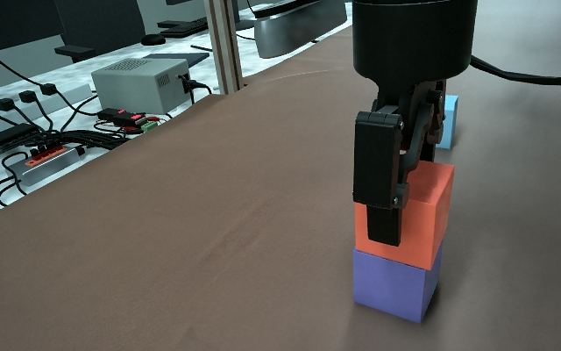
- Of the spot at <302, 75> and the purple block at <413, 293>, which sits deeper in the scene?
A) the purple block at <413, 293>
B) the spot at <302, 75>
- B
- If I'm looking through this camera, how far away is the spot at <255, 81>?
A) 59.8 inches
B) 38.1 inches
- B
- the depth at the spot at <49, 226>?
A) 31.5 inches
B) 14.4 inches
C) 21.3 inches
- C
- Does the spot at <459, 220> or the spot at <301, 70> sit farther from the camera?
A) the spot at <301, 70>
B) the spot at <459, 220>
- A
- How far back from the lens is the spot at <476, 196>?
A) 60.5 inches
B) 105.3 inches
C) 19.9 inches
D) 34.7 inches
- C
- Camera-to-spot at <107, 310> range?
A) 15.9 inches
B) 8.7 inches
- A
